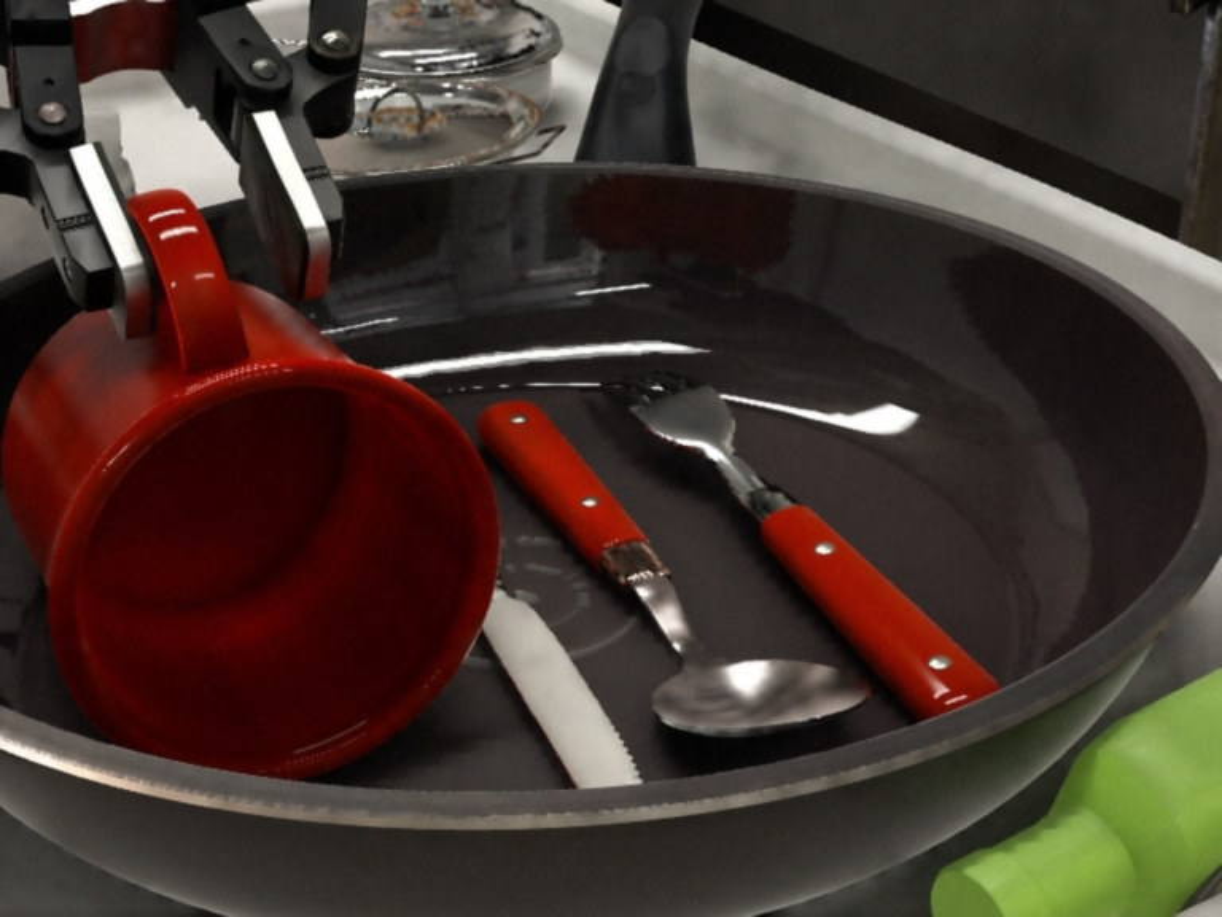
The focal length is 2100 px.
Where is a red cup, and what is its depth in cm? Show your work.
Location: (298, 596)
Edge pixels: (27, 367), (430, 703)
Apparent size = √((430 - 27)² + (703 - 367)²) = 525 px
Actual size ≈ 11.2 cm
Depth = focal length × actual size / apparent size = 2100 × 11.2 / 525 = 44.8 cm
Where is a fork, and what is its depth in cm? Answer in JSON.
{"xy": [847, 594], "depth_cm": 47.0}
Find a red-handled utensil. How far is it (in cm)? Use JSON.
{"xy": [554, 467], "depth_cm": 53.0}
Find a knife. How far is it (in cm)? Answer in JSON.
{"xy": [516, 623], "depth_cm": 47.7}
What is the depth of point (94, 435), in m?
0.411
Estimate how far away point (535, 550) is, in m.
0.514
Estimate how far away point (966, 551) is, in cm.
51.1
